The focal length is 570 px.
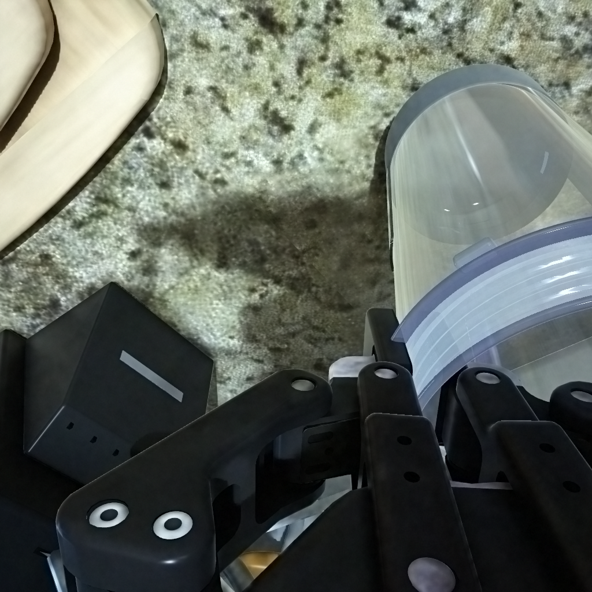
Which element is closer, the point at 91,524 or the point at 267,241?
the point at 91,524

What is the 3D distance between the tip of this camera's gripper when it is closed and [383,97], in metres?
0.153

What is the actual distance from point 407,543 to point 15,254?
13.34 inches

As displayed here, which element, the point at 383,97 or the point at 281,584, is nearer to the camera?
the point at 281,584

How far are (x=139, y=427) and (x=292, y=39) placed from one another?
0.715ft

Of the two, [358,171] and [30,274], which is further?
[30,274]

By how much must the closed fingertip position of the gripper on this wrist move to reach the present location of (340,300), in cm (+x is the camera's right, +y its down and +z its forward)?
(-0.2, -1.0, 19.8)

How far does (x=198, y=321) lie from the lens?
0.385 m

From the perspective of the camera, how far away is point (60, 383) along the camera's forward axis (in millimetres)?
307

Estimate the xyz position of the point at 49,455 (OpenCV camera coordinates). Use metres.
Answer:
(-0.124, 0.080, 0.287)

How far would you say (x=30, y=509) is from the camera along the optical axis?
251 millimetres

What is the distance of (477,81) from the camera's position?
217mm

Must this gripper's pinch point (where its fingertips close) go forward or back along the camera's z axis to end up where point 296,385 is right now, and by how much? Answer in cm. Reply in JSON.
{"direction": "back", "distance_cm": 5.2}

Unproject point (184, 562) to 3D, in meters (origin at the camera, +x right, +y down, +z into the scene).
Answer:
(-0.015, 0.036, 0.077)

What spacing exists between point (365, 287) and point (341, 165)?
0.287ft

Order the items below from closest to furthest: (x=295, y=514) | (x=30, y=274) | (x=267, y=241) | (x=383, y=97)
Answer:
(x=383, y=97) → (x=267, y=241) → (x=30, y=274) → (x=295, y=514)

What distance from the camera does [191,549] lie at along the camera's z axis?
0.078 m

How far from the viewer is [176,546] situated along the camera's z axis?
0.078 metres

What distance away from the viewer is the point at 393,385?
11.8cm

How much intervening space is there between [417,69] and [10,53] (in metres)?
0.177

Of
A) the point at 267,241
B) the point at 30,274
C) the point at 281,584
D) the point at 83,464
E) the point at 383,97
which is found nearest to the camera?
the point at 281,584

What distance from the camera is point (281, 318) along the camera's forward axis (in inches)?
14.97

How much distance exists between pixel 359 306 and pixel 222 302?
89 mm

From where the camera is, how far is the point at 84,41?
0.810 ft

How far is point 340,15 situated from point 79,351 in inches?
8.62

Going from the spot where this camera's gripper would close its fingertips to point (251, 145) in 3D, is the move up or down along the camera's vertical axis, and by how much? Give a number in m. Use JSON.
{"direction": "up", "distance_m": 0.091}

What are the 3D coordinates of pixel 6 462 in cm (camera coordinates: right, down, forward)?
(-13.4, 7.7, 26.4)
